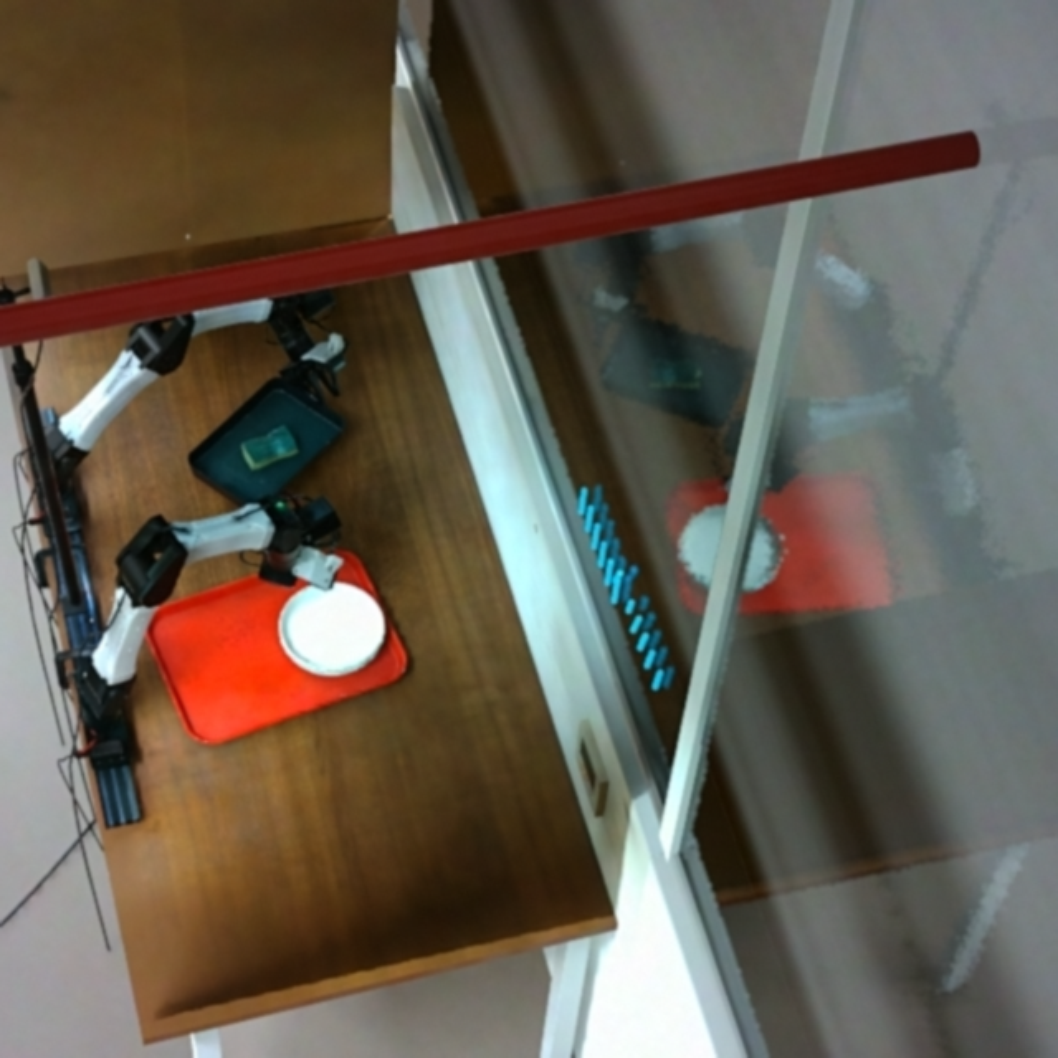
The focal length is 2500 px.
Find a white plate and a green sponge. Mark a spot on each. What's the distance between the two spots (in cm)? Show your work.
White plate: pixel (356, 617), depth: about 448.0 cm
Green sponge: pixel (276, 438), depth: about 468.5 cm
Offset in the image plane: about 36.6 cm
Depth offset = 468.5 - 448.0 = 20.5 cm
Distance = sqrt(offset in the image plane^2 + depth offset^2) = sqrt(36.6^2 + 20.5^2) = 42.0 cm
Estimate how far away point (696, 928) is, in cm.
376.6
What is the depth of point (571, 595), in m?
4.118
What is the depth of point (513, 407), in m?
4.338
